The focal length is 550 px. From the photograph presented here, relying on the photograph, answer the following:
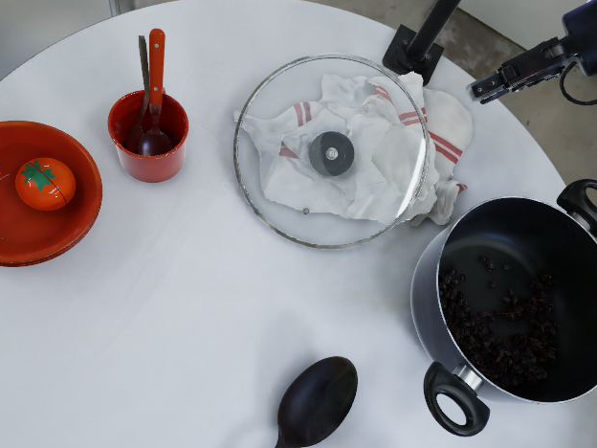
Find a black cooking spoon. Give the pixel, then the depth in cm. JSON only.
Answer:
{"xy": [322, 392], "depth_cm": 64.1}

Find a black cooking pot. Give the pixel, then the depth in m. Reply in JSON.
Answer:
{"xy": [596, 324], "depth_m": 0.684}

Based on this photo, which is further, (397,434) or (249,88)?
(249,88)

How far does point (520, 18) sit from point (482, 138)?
1.207 meters

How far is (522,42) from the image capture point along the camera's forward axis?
6.125 feet

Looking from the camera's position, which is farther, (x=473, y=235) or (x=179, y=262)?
(x=473, y=235)

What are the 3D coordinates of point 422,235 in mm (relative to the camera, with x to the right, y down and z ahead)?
(169, 15, 747)

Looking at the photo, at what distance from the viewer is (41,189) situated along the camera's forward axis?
606 millimetres

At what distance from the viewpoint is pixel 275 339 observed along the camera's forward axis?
26.04 inches

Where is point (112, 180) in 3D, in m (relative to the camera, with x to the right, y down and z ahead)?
(-0.227, -0.053, 0.688)

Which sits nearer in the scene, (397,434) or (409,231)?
(397,434)

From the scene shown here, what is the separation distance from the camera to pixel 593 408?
0.712 m

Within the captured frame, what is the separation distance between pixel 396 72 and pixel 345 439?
1.711 ft

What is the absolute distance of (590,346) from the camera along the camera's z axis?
67.9 cm

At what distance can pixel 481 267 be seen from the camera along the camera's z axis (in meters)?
0.745

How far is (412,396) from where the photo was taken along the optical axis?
2.200ft

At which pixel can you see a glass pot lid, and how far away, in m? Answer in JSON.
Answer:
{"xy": [348, 185], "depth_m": 0.717}

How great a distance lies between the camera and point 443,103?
0.822 m

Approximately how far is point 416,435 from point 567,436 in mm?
207

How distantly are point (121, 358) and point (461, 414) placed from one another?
411 mm

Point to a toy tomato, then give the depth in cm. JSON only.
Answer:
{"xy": [50, 190], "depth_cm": 60.9}
